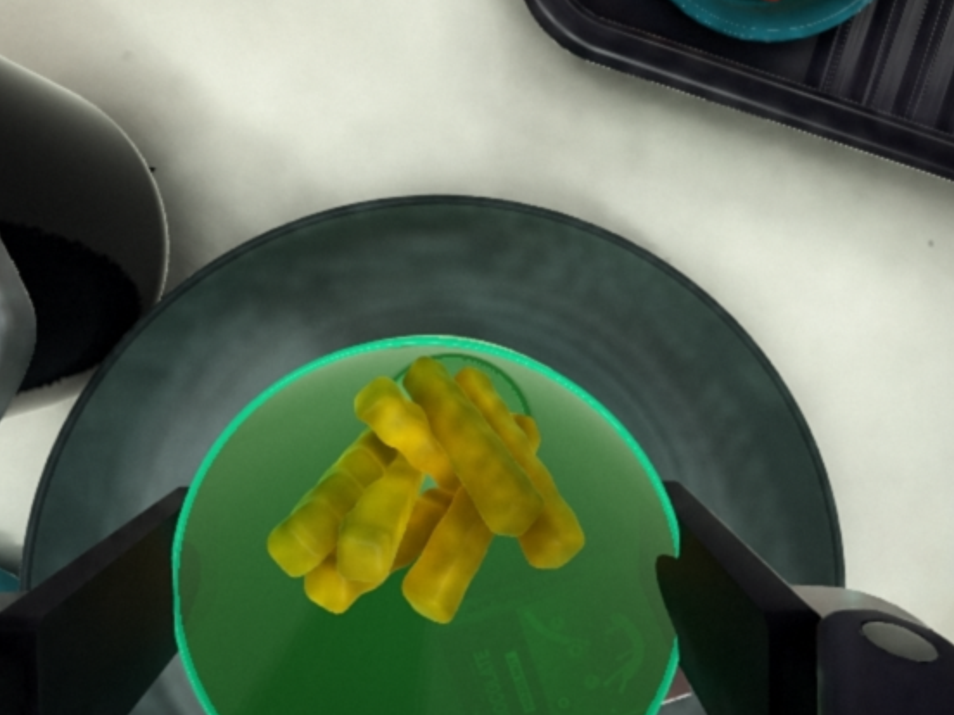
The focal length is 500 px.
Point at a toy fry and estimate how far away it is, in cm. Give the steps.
Position in the image: (457, 553)
Endpoints: (428, 542), (478, 568)
Span in the image = √((478 − 428)² + (568 − 542)²) = 56 px
Physical span ≈ 1.3 cm
Depth = focal length × physical span ÷ span in the image = 500 × 1.3 ÷ 56 = 11.6 cm
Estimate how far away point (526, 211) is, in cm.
14.8
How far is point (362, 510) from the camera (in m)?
0.106
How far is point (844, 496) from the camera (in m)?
0.192
